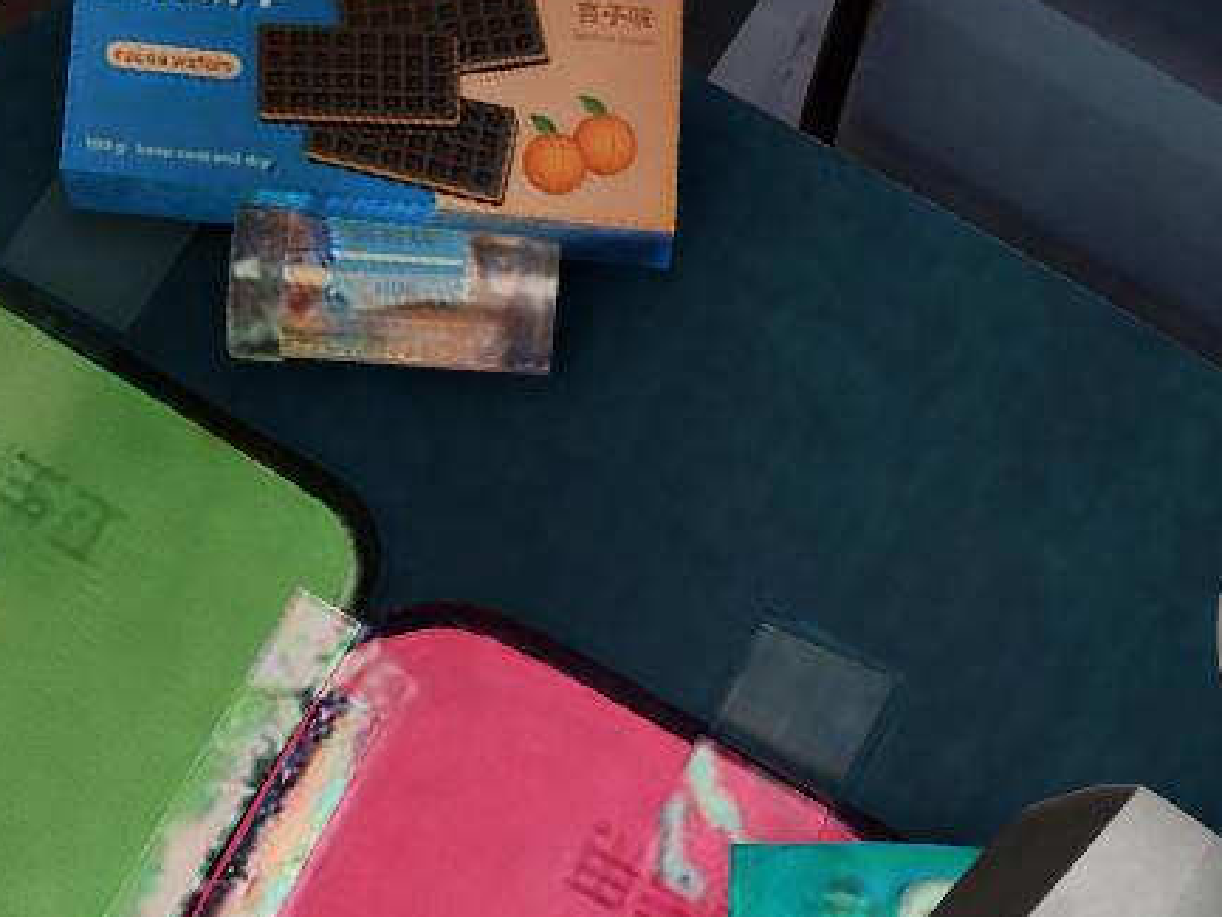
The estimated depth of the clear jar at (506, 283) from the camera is 4.7 ft.
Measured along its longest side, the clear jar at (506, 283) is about 0.3 ft.
